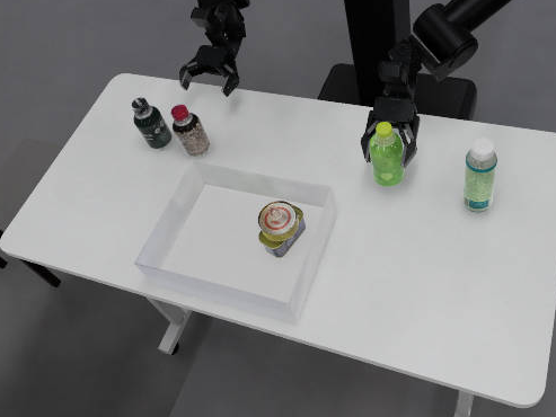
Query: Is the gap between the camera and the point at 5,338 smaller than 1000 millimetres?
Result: No
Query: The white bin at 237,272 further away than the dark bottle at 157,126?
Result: No
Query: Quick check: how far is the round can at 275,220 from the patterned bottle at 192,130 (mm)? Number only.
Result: 328
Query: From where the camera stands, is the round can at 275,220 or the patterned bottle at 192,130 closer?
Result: round can
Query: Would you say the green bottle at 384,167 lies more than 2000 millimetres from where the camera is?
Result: No
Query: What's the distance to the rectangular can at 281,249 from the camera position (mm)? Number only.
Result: 1151
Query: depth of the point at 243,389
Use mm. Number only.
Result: 1867
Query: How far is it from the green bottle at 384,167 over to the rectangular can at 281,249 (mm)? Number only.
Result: 259
